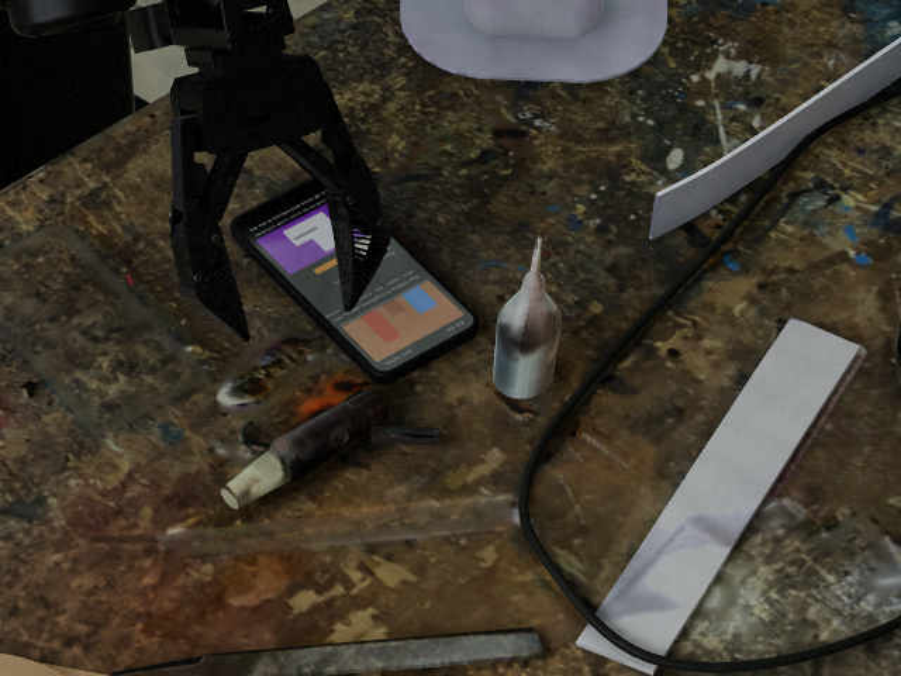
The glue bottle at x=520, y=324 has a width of 0.04 metres.
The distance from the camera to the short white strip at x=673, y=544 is 2.18 metres.
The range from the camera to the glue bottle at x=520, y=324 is 2.22 metres.
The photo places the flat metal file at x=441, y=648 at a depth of 2.12 metres.
